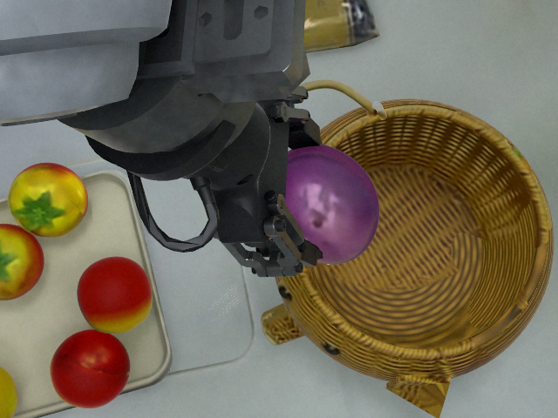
The estimated distance from the red yellow tomato @ (x=112, y=279) to the brown wicker basket @ (x=414, y=332) is 28.7 centimeters.
Of the spot at pixel (x=79, y=366) and the spot at pixel (x=182, y=172), the more distant from the viewpoint is the spot at pixel (x=79, y=366).
The estimated depth of the brown wicker basket @ (x=414, y=332) from the camera is 63.3 centimeters.
From where the picture was taken, the red yellow tomato @ (x=112, y=279) is about 58.8 centimeters away.
Of the spot at pixel (x=62, y=229) and the spot at pixel (x=227, y=167), the one sitting further away is the spot at pixel (x=62, y=229).
The camera's distance to the spot at pixel (x=473, y=293) comes out to 63.5 centimeters.
The camera's distance to the spot at pixel (x=214, y=15) comes out to 22.1 centimeters.
